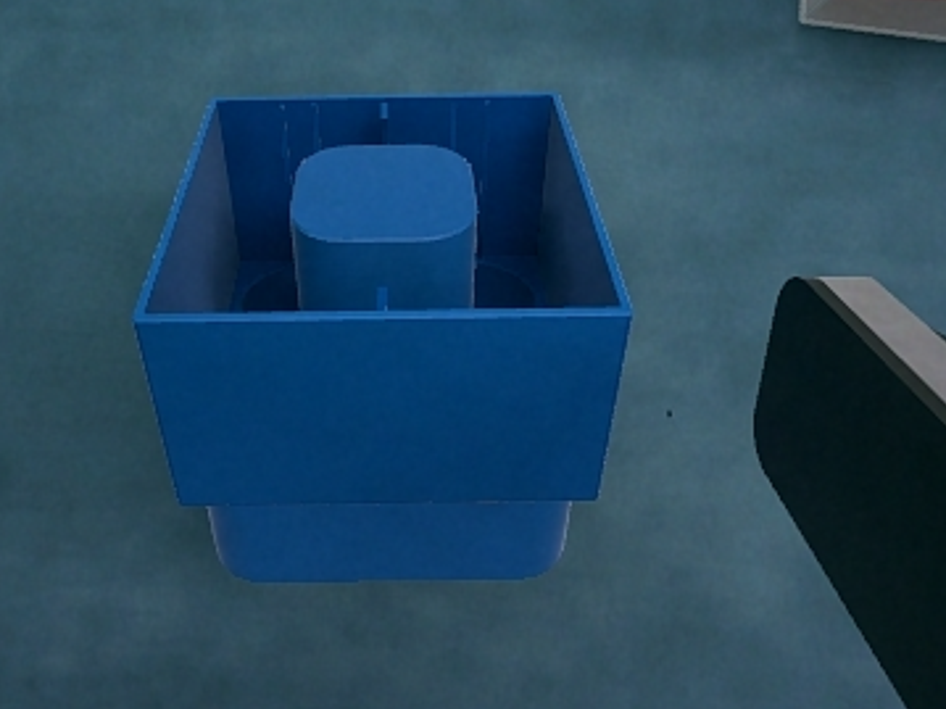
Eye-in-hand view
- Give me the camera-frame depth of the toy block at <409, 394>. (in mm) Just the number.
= 119
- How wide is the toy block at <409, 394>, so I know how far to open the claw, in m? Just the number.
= 0.062
